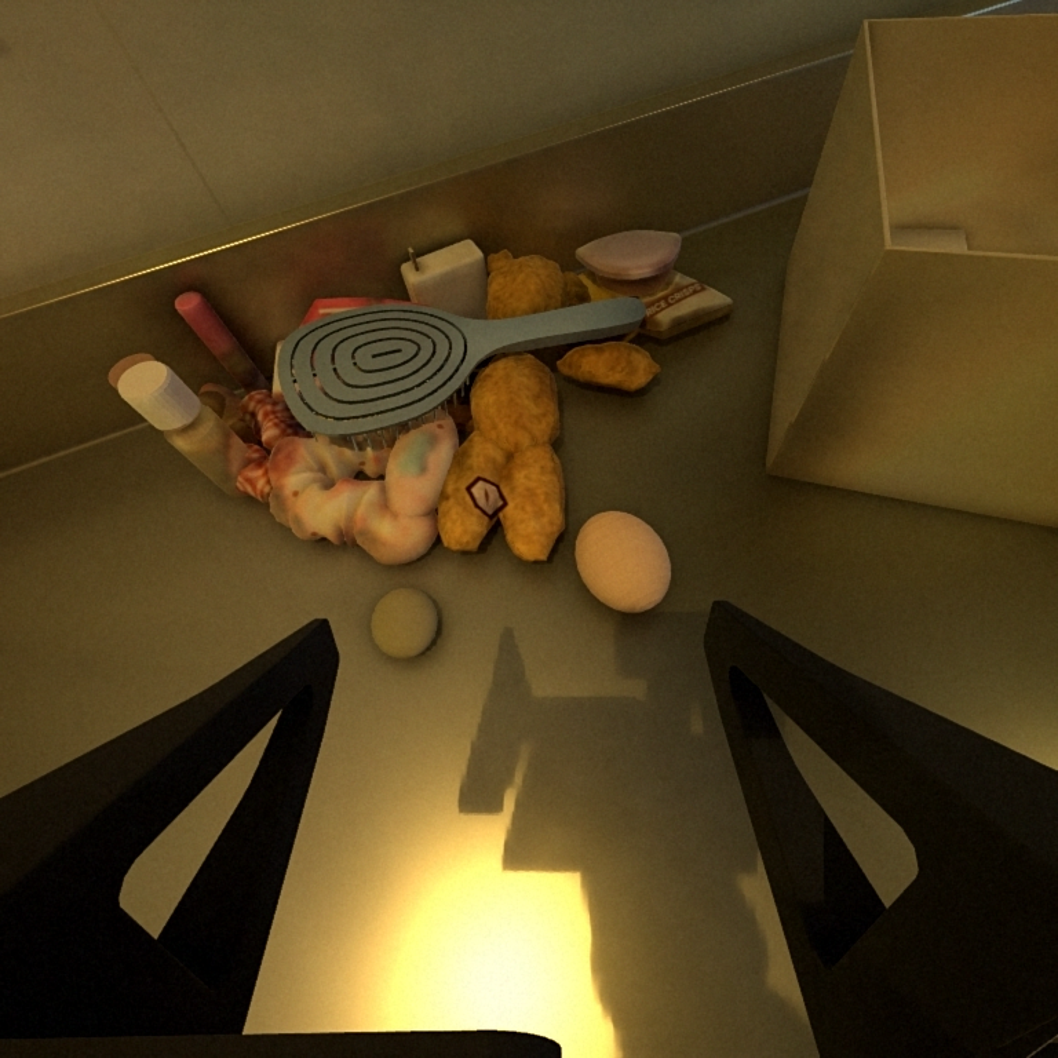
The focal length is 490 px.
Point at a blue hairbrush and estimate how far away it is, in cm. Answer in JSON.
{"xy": [380, 375], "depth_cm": 28.6}
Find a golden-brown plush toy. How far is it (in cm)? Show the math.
Position in the image: (522, 492)
Edges: (454, 452), (557, 458)
Span in the image = √((557 - 454)² + (458 - 452)²) = 103 px
Real span ≈ 6.2 cm
Distance from the camera = focal length × real span / span in the image = 490 × 6.2 / 103 = 29.5 cm
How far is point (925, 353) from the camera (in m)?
0.206
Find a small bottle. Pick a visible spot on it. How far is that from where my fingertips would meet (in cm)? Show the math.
Where the fingertips would meet: at (520, 629), depth ≈ 11.6 cm
Small bottle: at (222, 458), depth ≈ 29.9 cm
Forward = object depth - fingertip depth = 29.9 - 11.6 = 18.3 cm
Right of the fingertips ≈ -18.5 cm
Down from the fingertips ≈ -6.7 cm
Distance = √(forward² + right² + down²) = √(18.3² + (-18.5)² + (-6.7)²) = 26.9 cm
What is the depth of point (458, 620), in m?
0.273
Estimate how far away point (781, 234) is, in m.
0.414
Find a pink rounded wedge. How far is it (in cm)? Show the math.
Position in the image: (628, 255)
Edges: (581, 263), (674, 263)
Span in the image = 674 - 581 = 93 px
Real span ≈ 6.6 cm
Distance from the camera = focal length × real span / span in the image = 490 × 6.6 / 93 = 34.8 cm
